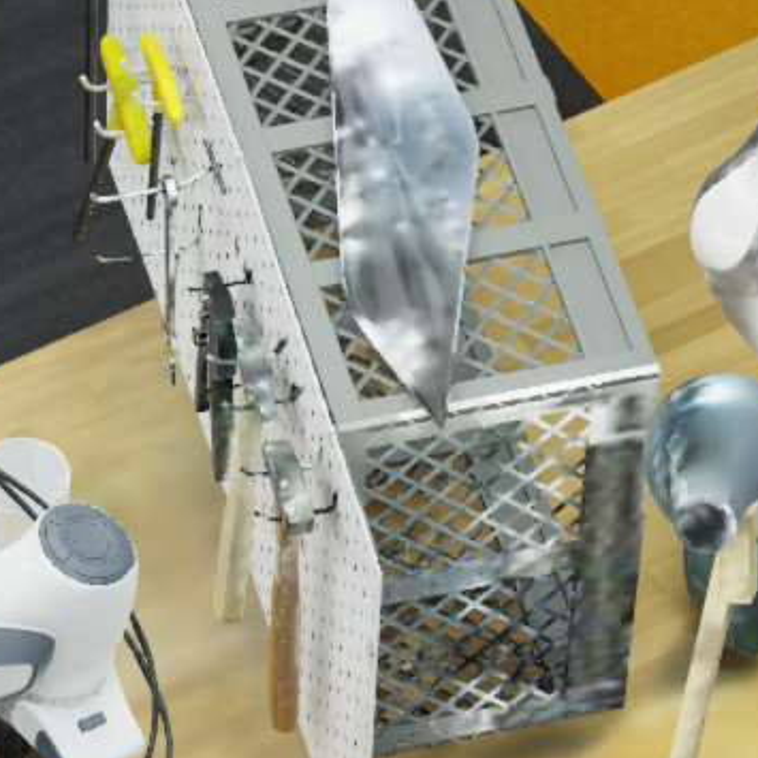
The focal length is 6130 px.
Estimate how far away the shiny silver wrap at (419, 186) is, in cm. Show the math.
Real size ~ 10.4 cm
Edge pixels: (337, 191), (476, 183)
Apparent size = sqrt((476 - 337)**2 + (191 - 183)**2) = 139 px
Depth = focal length * real size / apparent size = 6130 * 10.4 / 139 = 458.6 cm
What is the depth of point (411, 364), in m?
4.457
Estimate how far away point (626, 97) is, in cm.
519.5
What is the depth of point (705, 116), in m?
5.180
